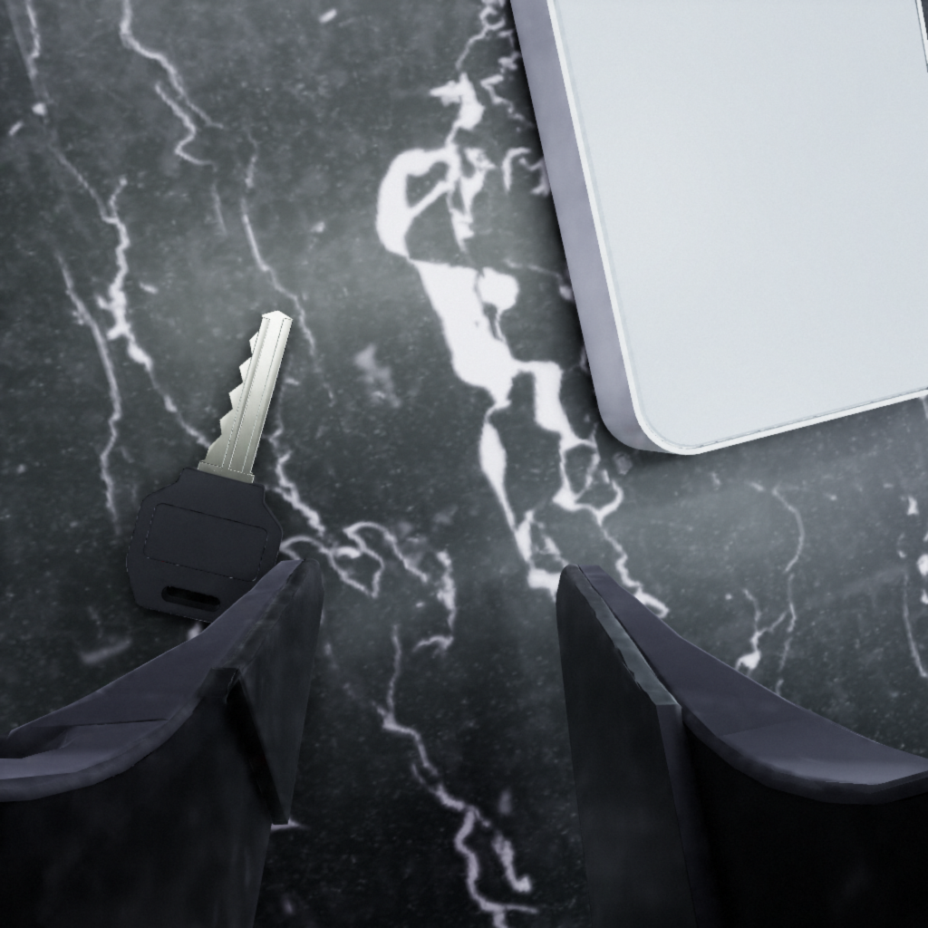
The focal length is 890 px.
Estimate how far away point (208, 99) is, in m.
0.17
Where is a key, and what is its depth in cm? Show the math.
Location: (227, 554)
Edges: (185, 617), (267, 312)
Span in the image = sqrt((267 - 185)^2 + (617 - 312)^2) = 316 px
Physical span ≈ 5.8 cm
Distance from the camera = focal length * physical span / span in the image = 890 * 5.8 / 316 = 16.3 cm
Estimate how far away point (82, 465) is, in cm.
16.6
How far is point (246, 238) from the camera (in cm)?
16.8
